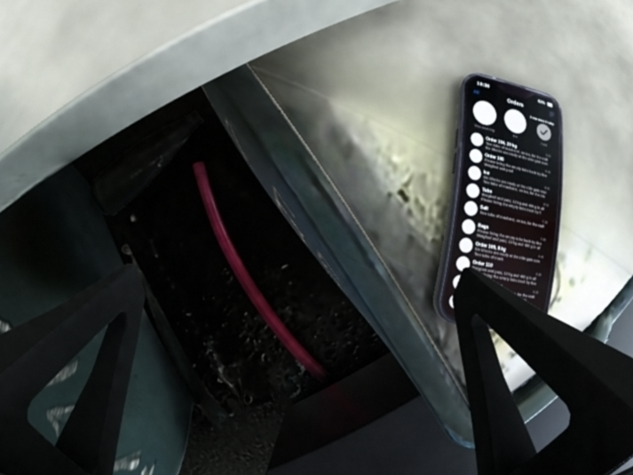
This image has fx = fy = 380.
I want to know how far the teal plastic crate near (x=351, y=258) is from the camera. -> ~19.9 cm
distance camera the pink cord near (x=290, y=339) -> ~60.8 cm
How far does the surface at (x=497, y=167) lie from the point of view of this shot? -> ~20.0 cm
